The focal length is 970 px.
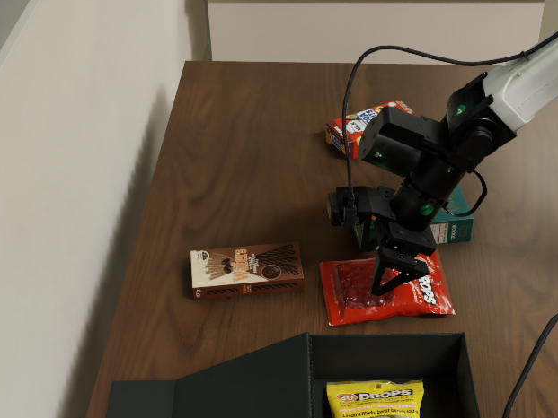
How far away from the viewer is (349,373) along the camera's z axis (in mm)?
1167

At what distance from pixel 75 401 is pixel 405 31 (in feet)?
3.70

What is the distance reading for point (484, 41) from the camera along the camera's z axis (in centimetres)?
208.2

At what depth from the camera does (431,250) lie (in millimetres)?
1186

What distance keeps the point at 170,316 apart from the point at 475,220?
465 millimetres

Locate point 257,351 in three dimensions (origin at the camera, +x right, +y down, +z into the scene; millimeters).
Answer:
(-25, 168, 1146)

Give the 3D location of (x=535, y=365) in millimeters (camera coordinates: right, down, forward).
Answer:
(315, 192, 1188)

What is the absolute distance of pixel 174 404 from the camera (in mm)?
1151

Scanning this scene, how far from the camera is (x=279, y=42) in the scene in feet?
6.91

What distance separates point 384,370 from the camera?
1.16 metres

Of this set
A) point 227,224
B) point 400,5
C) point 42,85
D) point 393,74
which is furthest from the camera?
point 400,5

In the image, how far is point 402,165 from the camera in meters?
1.14

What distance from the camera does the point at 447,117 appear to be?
1.16 meters

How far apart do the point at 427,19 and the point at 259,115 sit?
1.968ft

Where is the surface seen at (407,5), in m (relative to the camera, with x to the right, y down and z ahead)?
(0.270, -0.428, 2.037)

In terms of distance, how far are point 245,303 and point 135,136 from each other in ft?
1.62

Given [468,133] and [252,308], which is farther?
[252,308]

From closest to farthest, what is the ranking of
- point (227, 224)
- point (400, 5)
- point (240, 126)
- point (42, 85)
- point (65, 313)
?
1. point (42, 85)
2. point (65, 313)
3. point (227, 224)
4. point (240, 126)
5. point (400, 5)

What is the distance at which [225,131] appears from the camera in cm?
159.7

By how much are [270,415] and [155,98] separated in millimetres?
904

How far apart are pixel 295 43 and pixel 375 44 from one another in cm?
17.3

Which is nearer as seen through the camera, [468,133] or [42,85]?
[468,133]

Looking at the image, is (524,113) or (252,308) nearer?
(524,113)
